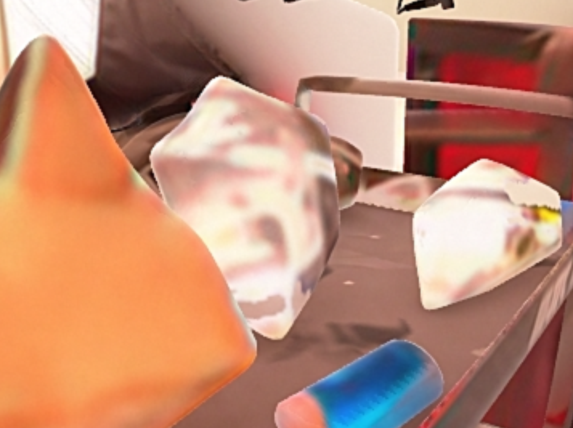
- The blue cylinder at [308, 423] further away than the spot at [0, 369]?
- yep
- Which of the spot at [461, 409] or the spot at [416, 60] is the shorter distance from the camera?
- the spot at [461, 409]
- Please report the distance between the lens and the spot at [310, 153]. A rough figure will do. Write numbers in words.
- thirty-nine centimetres
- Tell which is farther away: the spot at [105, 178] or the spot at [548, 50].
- the spot at [548, 50]
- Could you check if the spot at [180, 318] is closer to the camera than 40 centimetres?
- yep
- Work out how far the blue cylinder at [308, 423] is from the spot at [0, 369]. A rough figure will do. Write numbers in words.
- thirteen centimetres
